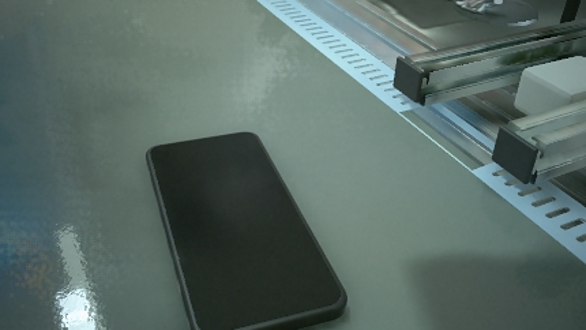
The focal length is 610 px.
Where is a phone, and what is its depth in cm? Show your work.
Location: (247, 252)
Opposite edges: (169, 252), (303, 217)
Span in pixels = sqrt((303 - 169)**2 + (252 - 217)**2) = 138 px
True span ~ 7.5 cm
Distance = focal length * true span / span in pixels = 610 * 7.5 / 138 = 33.2 cm
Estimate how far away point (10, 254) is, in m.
0.320
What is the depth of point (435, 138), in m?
0.426
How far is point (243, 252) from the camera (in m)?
0.311
